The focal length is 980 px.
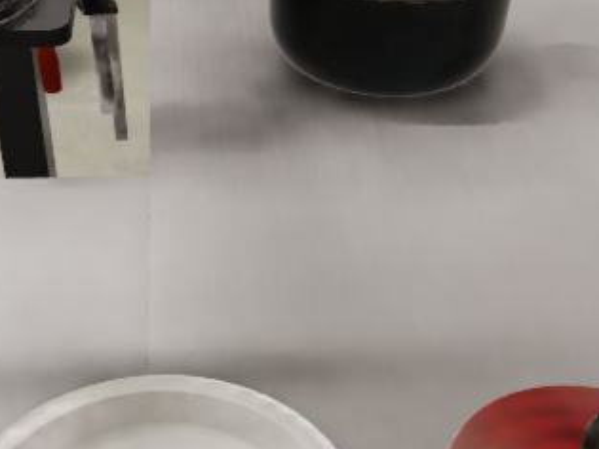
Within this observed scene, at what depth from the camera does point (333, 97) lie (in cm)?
97.7

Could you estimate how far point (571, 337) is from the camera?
70.1 centimetres

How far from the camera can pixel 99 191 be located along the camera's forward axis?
823mm

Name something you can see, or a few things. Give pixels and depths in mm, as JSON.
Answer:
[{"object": "black pot", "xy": [377, 56], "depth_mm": 934}]

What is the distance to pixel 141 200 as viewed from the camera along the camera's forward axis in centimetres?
81.4

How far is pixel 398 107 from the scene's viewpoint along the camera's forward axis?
0.967 m

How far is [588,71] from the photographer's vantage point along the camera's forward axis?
3.447 feet

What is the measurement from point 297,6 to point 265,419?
0.479 meters

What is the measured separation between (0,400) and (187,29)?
1.882 ft

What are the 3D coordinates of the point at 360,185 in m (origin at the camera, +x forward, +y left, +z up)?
(0.850, -0.051, 0.032)

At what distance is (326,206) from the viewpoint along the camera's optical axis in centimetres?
82.1

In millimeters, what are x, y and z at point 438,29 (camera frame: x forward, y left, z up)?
(925, -126, 176)

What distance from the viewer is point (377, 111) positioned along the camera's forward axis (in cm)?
95.9
